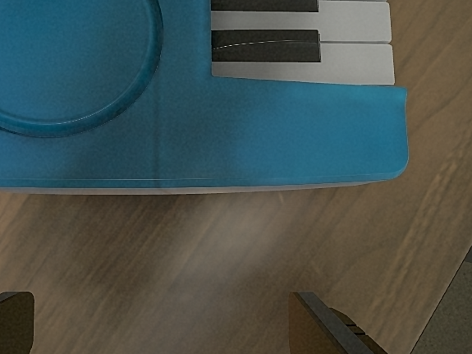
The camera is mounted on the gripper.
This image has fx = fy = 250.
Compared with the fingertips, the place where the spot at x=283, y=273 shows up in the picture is higher.
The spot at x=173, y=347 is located 3.7 cm from the end effector's fingertips.
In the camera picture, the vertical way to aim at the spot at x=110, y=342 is down.
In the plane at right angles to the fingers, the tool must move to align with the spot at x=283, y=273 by 5.0 cm to the right and 0.5 cm up.
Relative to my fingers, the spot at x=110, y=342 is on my left.
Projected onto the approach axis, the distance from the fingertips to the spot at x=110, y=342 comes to 2.5 cm.
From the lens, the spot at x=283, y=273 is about 11.8 cm away.
